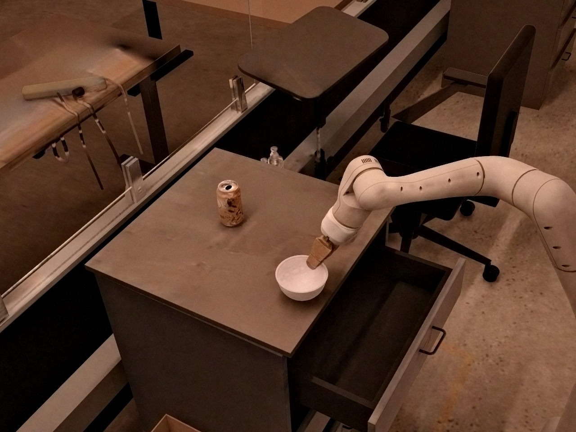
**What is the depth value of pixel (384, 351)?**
1.8 metres.

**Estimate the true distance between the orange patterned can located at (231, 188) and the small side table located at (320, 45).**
0.8 metres.

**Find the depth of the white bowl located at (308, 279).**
1.7 metres.

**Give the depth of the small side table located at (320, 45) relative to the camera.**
2.4 metres.

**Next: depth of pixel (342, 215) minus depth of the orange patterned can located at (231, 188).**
-0.3 metres.

